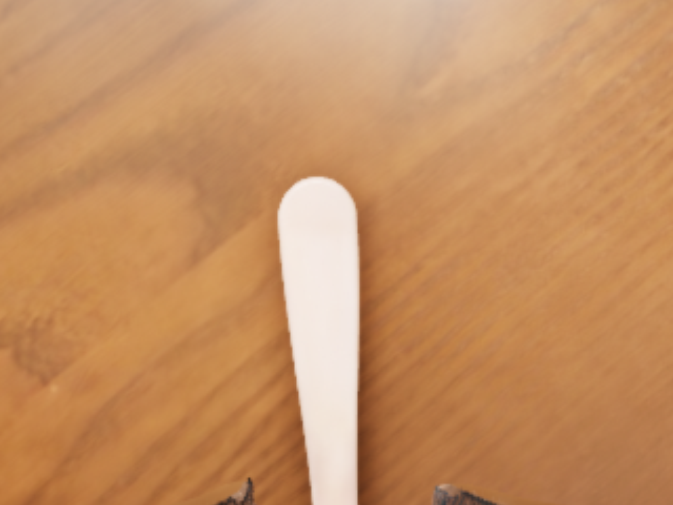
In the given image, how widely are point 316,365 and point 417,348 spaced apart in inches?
1.21

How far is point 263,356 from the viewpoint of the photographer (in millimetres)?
183

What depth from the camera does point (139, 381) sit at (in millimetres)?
184

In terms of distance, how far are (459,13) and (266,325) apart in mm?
106

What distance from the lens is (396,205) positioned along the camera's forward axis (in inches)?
7.03

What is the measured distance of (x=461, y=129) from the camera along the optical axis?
177 mm

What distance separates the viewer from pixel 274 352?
18.3 cm

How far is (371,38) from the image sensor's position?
6.89 inches

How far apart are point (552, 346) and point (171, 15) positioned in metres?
0.146

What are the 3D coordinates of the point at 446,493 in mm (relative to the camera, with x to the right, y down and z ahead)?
(22, 47, 124)

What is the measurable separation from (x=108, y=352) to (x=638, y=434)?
0.156 meters

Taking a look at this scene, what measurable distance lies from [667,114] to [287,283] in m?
0.119

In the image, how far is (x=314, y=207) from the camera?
17.1cm

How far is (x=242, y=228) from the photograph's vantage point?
0.590 ft

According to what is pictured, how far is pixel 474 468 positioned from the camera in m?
0.184

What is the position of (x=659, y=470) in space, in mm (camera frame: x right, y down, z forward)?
(94, 63, 183)

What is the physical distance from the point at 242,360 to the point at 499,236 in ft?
0.272

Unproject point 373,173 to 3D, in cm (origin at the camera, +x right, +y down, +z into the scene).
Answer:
(1.1, -2.3, 17.8)
